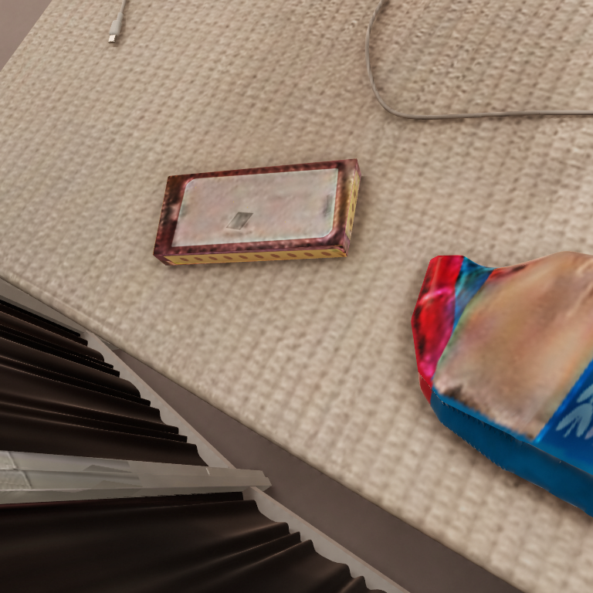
Straight-line distance, the grey usb cable located at column 467, row 115 to the spot at pixel column 567, row 286? A rough figure will do. Answer: Approximately 15 cm.
i need the depth for the spot at pixel column 560, row 279
A rough figure will do. Answer: Approximately 28 cm.
Tell me how far into the scene the grey usb cable located at column 467, row 115 sits, measured from the camera. A rough figure will do. Answer: Approximately 36 cm.
How much deeper does the spot at pixel column 110, row 357 sit in the image than the spot at pixel column 531, row 282? A rough figure will do. Answer: Approximately 80 cm.
Of the two, the spot at pixel column 567, row 286 and the spot at pixel column 315, row 228, which is closest to the camera? Answer: The spot at pixel column 567, row 286.
Estimate the true distance between the spot at pixel column 560, row 279 and the spot at pixel column 110, row 357. A rough figure will do. Answer: Approximately 95 cm.
What depth would a depth sensor at the camera report for the spot at pixel column 266, row 243? A rough figure will do. Answer: Approximately 35 cm.
Please tell me the depth of the spot at pixel column 472, row 415 as seen from the camera. A rough figure will do. Answer: Approximately 27 cm.
